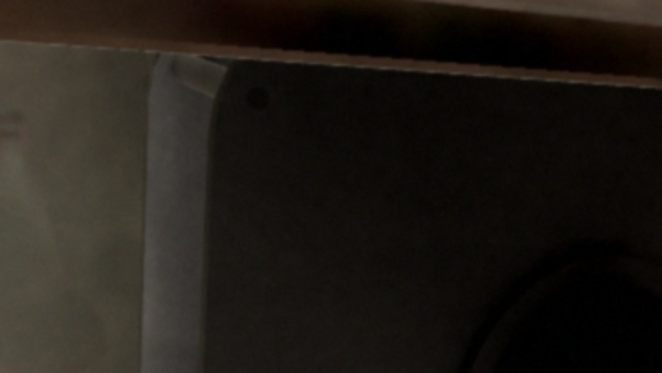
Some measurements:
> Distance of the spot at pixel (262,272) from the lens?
60.7 centimeters
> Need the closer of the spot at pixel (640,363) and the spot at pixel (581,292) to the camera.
The spot at pixel (640,363)
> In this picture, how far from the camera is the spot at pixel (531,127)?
65.6 centimeters
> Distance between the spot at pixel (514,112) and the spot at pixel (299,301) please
17.4 centimeters
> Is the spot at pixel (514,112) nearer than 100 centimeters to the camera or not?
Yes
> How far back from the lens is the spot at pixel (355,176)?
61.6 centimeters
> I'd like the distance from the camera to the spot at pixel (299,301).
61.9 centimeters
